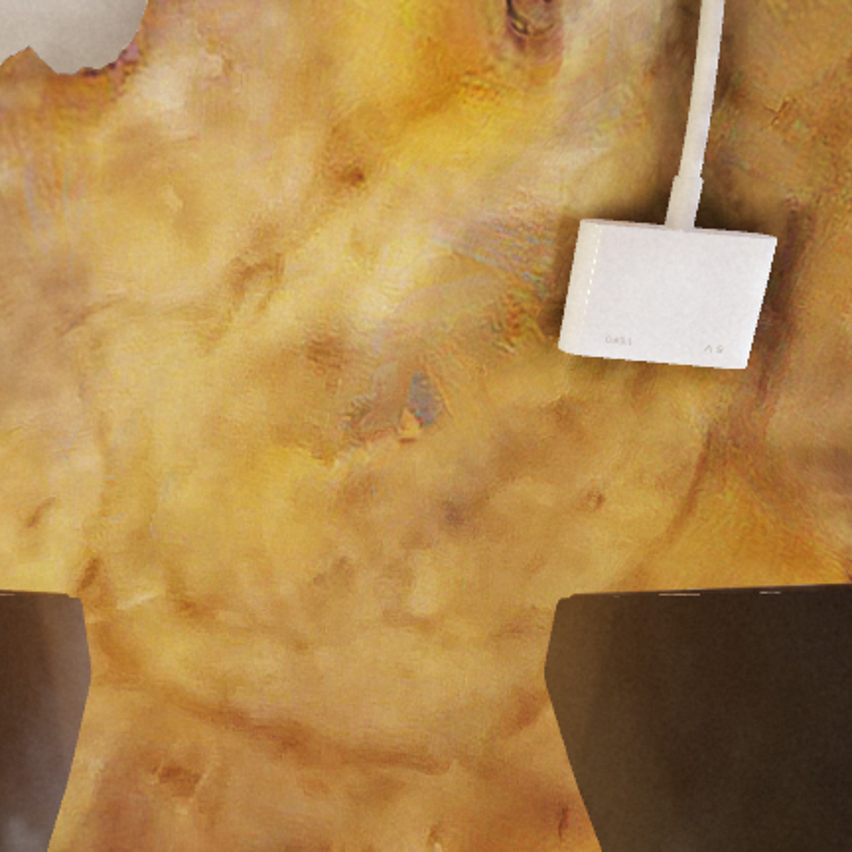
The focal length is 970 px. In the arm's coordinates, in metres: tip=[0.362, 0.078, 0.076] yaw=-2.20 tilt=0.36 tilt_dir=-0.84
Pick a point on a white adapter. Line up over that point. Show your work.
White adapter: pixel (663, 267)
Spot straight below the gripper: (263, 441)
Error right in the image ≈ 0.077 m
Error up in the image ≈ 0.036 m
Image right, in the arm's axes = (cos(yaw), sin(yaw)) = (cos(-2.20), sin(-2.20)) = (-0.589, -0.808)
Image up, in the arm's axes = (-sin(yaw), cos(yaw)) = (0.808, -0.589)
Move = error right × image right + error up × image up = 0.077 × (-0.589, -0.808) + 0.036 × (0.808, -0.589) = (-0.016, -0.083) m
Target = tip + move = (0.362, 0.078) + (-0.016, -0.083) = (0.346, -0.005) m
Distance to move = √((-0.016)² + (-0.083)²) = 0.085 m
Already lined up (within 0.02 m)? 0.085 ≥ 0.02, so no
